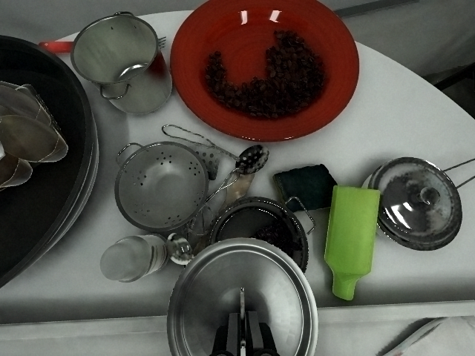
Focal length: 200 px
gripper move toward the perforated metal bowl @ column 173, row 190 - 0.080 metres to the left, 0.095 metres up and 0.101 metres forward
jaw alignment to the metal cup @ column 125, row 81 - 0.121 metres to the left and 0.205 metres up
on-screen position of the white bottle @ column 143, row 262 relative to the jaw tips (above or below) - above
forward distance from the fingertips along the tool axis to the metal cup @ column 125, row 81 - 0.054 metres
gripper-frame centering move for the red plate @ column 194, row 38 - 0.065 metres to the left and 0.314 metres up
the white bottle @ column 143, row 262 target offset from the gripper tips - 0.085 metres to the left, 0.027 metres up and 0.044 metres forward
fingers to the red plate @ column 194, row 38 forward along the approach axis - 0.116 metres
